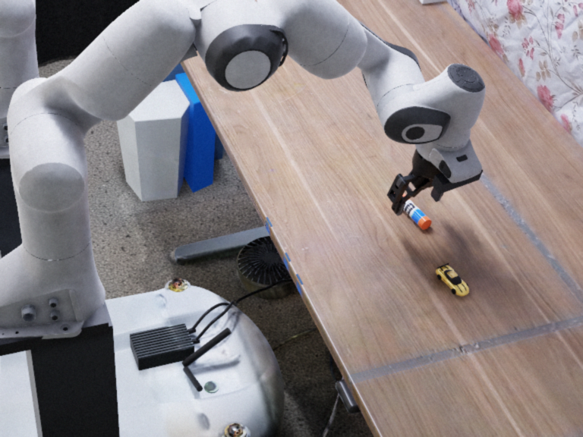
> Check whether the distance from the camera to the yellow toy car located at x=451, y=278 exceeds 4 metres. (yes/no)
No.
> What's the range from the camera to the glue stick located at x=424, y=222? Report lengths in meters.
2.04 metres.
> The point at x=59, y=171: more than 3 metres from the lens or not? (yes/no)
No.
> How far is the point at x=350, y=152 from where the picture was taken? Report lengths in meters.
2.22 metres.
> how far away is the point at x=363, y=87 from the camera in this shot
Report lengths in meters.
2.41 metres.
> Of the point at x=417, y=86 and the point at x=300, y=148, which sits deeper in the scene?
The point at x=300, y=148.
> How much distance lies between the yellow toy car located at x=451, y=278 and the glue stick located at x=424, y=222, point to point? Report lengths in meters.
0.16 metres.
> Looking at this photo, what's the depth of the point at x=355, y=398? Report lengths in meters.
1.74 metres.
